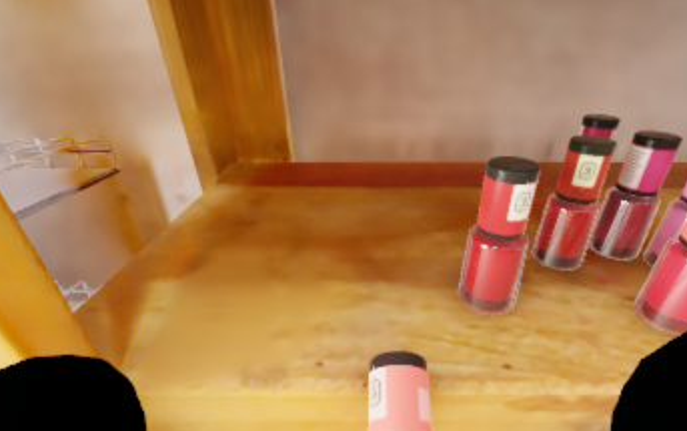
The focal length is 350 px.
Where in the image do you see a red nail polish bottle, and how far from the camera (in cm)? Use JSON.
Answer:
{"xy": [505, 265], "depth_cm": 15.2}

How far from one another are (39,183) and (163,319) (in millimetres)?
209

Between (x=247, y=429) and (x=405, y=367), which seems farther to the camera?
(x=247, y=429)

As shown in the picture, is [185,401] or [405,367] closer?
[405,367]

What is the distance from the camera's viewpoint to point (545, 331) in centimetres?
15.3

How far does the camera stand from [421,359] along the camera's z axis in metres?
0.120

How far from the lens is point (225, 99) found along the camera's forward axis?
40.5 centimetres

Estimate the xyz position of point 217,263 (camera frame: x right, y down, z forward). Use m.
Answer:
(-0.076, 0.032, 0.223)

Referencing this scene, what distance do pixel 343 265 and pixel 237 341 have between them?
0.250 feet

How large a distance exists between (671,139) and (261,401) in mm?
238

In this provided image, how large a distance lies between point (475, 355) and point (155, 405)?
13.4 cm

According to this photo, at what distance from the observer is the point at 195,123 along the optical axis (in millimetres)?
342

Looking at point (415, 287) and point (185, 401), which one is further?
point (415, 287)

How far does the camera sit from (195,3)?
0.339 meters

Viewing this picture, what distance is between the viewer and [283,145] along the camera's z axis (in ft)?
1.372

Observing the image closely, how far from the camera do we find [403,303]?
0.585 feet

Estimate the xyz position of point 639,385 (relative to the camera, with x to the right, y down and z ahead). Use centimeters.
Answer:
(1.2, 0.7, 1.2)

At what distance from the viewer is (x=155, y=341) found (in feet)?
0.544
